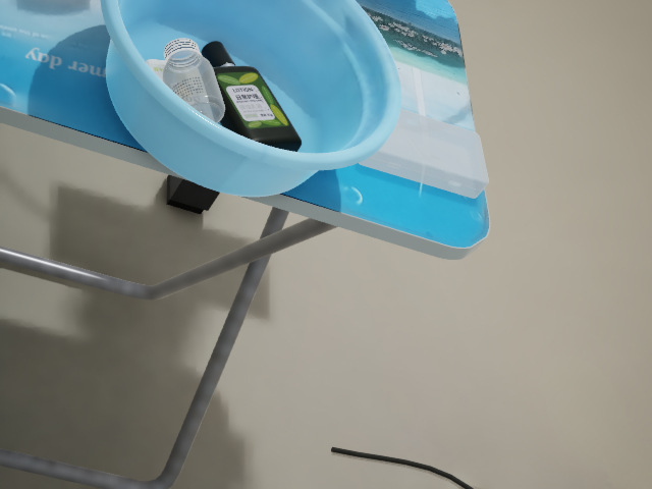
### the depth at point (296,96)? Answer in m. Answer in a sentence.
The camera is separated from point (296,96) by 1.37 m.

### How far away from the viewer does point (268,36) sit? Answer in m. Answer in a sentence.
The depth at point (268,36) is 1.37 m.

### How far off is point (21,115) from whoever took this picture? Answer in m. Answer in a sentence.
Point (21,115) has a depth from the camera of 1.22 m.

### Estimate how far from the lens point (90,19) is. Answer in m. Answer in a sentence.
The distance between the lens and point (90,19) is 1.33 m.

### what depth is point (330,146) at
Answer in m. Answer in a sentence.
In this image, the depth of point (330,146) is roughly 1.32 m.

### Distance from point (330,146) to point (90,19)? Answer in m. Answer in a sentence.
The direct distance between point (90,19) and point (330,146) works out to 0.23 m.

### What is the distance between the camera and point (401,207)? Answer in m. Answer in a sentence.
Relative to the camera, point (401,207) sits at a depth of 1.37 m.

